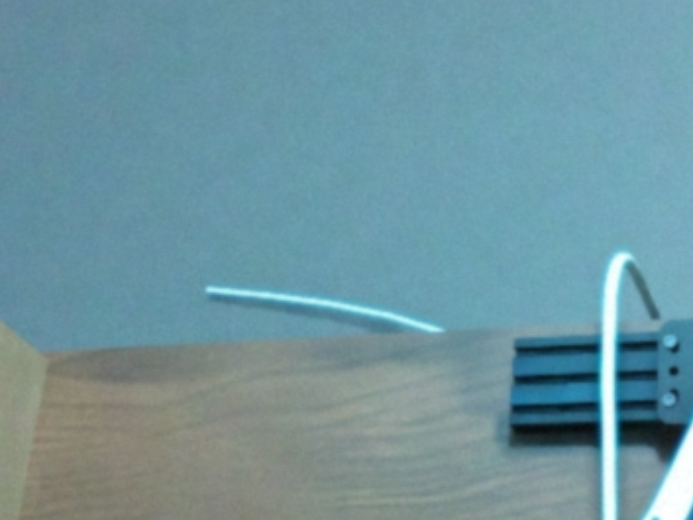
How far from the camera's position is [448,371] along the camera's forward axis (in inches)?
39.39

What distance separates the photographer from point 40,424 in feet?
3.601

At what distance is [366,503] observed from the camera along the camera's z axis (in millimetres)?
979

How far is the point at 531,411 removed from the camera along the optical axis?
0.953 metres

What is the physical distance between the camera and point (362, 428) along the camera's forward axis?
1.004m

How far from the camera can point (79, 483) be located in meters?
1.063

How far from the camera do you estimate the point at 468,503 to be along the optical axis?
953 millimetres

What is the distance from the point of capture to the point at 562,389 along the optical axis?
0.946 meters

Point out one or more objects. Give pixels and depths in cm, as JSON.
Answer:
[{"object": "white power cord", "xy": [607, 456], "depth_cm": 90.7}]
